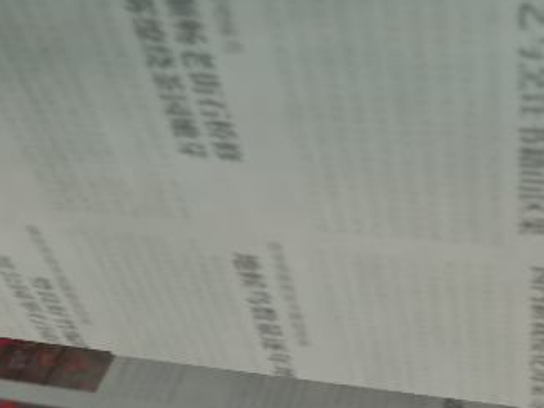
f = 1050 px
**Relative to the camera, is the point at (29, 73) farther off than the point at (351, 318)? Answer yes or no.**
No

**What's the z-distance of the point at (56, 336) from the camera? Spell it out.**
Three hundred sixteen millimetres

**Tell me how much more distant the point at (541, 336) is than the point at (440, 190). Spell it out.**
Thirty-four millimetres

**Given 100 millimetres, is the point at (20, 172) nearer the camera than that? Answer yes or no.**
No

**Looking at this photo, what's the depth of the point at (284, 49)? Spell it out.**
One hundred ninety-six millimetres

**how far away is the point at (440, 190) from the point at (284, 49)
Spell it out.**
Forty-seven millimetres

